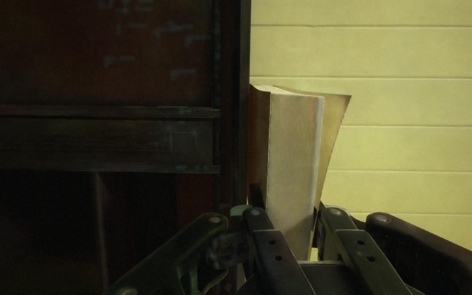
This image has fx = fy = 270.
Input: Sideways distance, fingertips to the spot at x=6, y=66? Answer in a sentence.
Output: The side offset from the fingertips to the spot at x=6, y=66 works out to 20.0 cm left.
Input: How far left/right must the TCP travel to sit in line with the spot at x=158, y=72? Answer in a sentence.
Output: The lateral move that lines the hand up with the spot at x=158, y=72 is 8.3 cm left.
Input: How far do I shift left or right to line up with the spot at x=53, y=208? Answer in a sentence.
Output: The lateral move that lines the hand up with the spot at x=53, y=208 is 25.9 cm left.
